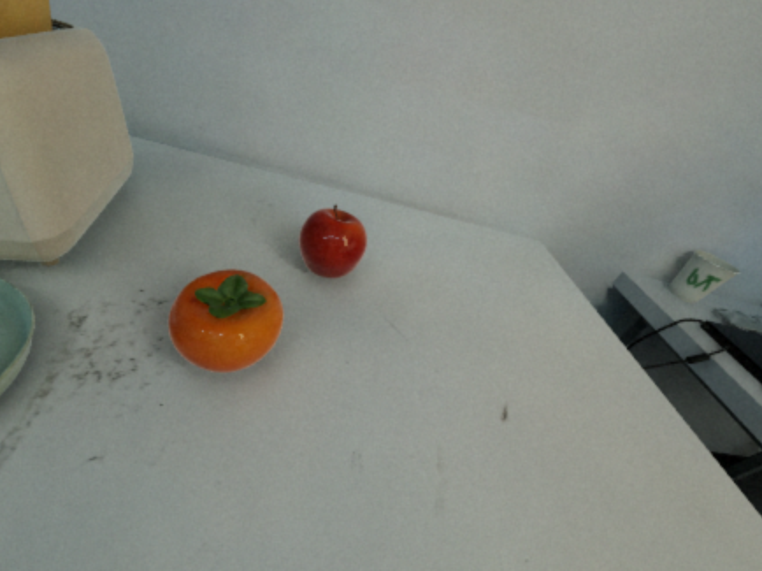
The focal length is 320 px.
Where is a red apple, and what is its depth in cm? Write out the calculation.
Pixel: (332, 229)
Edge pixels: (307, 267), (356, 217)
Apparent span = √((356 - 307)² + (267 - 217)²) = 70 px
Physical span ≈ 7.9 cm
Depth = focal length × physical span / apparent span = 320 × 7.9 / 70 = 36.1 cm
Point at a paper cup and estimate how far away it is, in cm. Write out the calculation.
Pixel: (694, 280)
Edge pixels: (687, 302), (720, 258)
Apparent span = √((720 - 687)² + (302 - 258)²) = 55 px
Physical span ≈ 11.7 cm
Depth = focal length × physical span / apparent span = 320 × 11.7 / 55 = 68.1 cm
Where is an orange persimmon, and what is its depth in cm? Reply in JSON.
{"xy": [230, 339], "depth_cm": 22.3}
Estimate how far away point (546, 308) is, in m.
0.48
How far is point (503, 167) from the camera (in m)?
0.59
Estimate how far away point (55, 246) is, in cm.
27.0
